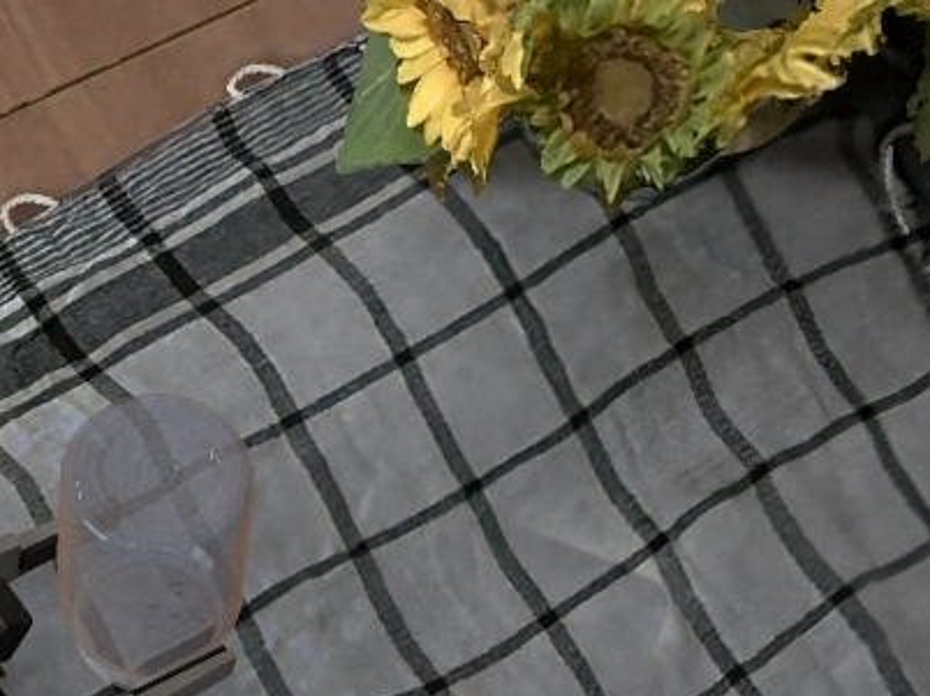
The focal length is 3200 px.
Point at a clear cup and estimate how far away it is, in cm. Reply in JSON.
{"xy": [172, 586], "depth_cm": 113.8}
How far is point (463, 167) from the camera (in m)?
1.162
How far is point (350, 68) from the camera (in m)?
1.366
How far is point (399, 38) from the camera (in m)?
1.179
